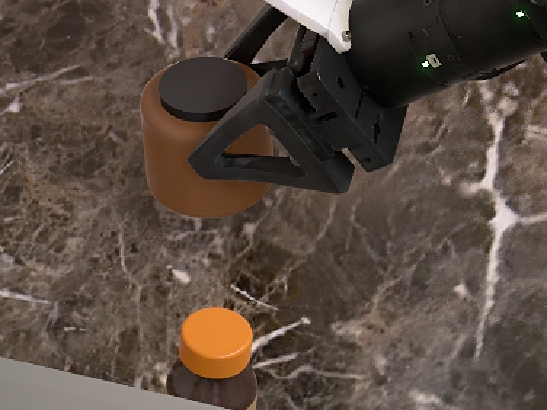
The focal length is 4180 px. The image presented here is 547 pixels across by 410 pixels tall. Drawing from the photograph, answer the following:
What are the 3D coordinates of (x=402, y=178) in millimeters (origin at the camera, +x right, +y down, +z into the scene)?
(66, -14, 2138)

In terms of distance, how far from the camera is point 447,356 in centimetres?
204.9

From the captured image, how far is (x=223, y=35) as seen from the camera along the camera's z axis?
2207mm

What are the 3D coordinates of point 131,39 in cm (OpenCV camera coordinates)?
(-7.5, -8.7, 219.9)

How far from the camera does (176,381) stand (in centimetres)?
192.3

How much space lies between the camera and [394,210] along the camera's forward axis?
2.12 metres

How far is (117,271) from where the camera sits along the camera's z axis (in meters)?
2.08

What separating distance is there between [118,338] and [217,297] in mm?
57

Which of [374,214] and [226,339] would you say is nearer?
[226,339]

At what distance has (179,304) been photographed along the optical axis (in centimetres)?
206.2

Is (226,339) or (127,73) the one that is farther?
(127,73)

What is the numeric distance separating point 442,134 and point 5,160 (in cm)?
22.8

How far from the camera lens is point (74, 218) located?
2.10m

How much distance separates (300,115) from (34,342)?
0.18m

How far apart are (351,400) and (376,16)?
0.619ft

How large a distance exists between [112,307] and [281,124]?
0.466ft

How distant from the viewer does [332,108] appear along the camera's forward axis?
1.98 m

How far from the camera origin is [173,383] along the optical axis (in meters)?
1.93

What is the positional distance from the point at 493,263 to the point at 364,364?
10.0 cm

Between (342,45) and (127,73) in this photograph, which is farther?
(127,73)

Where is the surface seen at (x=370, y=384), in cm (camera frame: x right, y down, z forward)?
(4.7, 8.7, 203.2)
